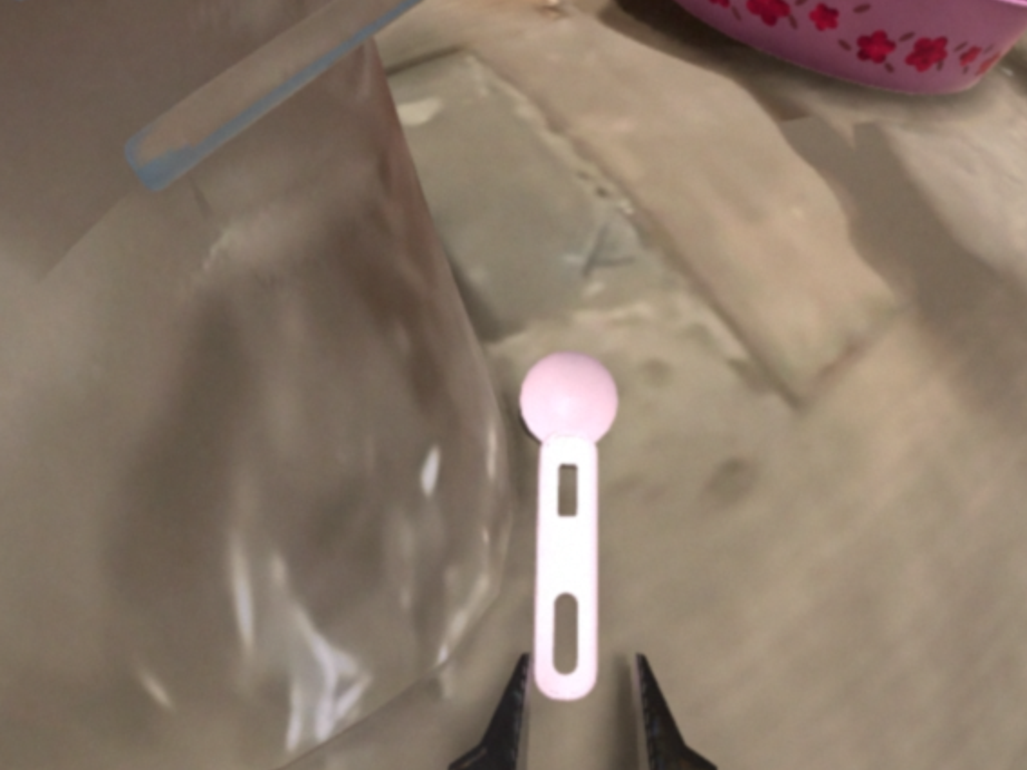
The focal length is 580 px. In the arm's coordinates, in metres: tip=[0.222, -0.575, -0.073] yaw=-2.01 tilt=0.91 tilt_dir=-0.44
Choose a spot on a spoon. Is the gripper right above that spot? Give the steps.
Spoon: pixel (566, 426)
Where the gripper would land: (582, 657)
Gap right in the picture ≈ -0.004 m
Gap up in the picture ≈ 0.061 m
Picture right, in the arm's axes = (cos(yaw), sin(yaw)) = (cos(-2.01), sin(-2.01)) = (-0.425, -0.905)
Picture up, in the arm's axes = (-sin(yaw), cos(yaw)) = (0.905, -0.425)
Move = gap right * picture right + gap up * picture up = -0.004 * (-0.425, -0.905) + 0.061 * (0.905, -0.425) = (0.057, -0.022) m
Goal = tip + move = (0.222, -0.575) + (0.057, -0.022) = (0.279, -0.597) m
Length of the move = sqrt(0.057^2 + (-0.022)^2) = 0.061 m
Lined up (within 0.02 m)? 0.061 >= 0.02, so no
